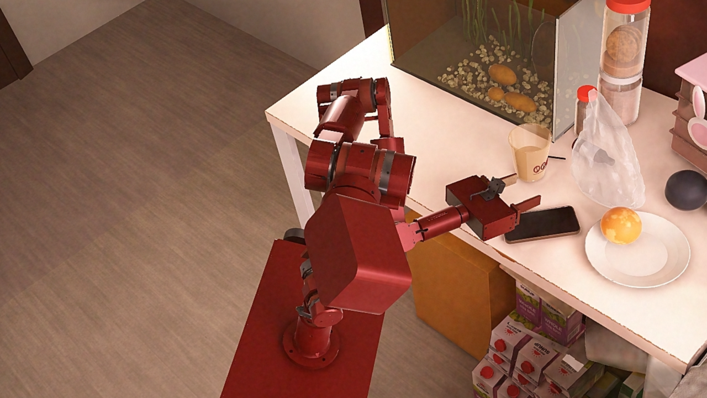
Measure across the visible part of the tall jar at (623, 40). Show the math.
True span: about 8.9 cm
Edge pixels: (602, 39), (646, 43)
Span in pixels = sqrt((646 - 602)^2 + (43 - 39)^2) = 44 px
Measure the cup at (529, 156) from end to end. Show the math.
True span: about 12.6 cm
Edge pixels: (529, 123), (529, 181)
Span in pixels = 181 - 123 = 58 px
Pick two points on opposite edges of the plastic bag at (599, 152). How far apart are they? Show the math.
True span: about 13.5 cm
Edge pixels: (571, 161), (631, 143)
Span in pixels = sqrt((631 - 571)^2 + (161 - 143)^2) = 63 px
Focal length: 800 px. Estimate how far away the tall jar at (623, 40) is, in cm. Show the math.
Depth = focal length * true span / span in pixels = 800 * 8.9 / 44 = 161.8 cm
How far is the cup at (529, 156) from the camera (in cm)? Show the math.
Depth = focal length * true span / span in pixels = 800 * 12.6 / 58 = 173.8 cm
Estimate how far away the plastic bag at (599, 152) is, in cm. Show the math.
Depth = focal length * true span / span in pixels = 800 * 13.5 / 63 = 171.4 cm
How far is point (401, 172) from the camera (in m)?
1.233
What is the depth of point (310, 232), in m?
0.848
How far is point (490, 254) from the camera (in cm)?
164.1
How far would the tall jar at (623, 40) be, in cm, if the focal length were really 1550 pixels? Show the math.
Depth = focal length * true span / span in pixels = 1550 * 8.9 / 44 = 313.5 cm
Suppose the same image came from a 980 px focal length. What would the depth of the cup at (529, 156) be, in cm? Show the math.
Depth = focal length * true span / span in pixels = 980 * 12.6 / 58 = 212.9 cm
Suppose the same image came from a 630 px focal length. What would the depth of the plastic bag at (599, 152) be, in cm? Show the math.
Depth = focal length * true span / span in pixels = 630 * 13.5 / 63 = 135.0 cm
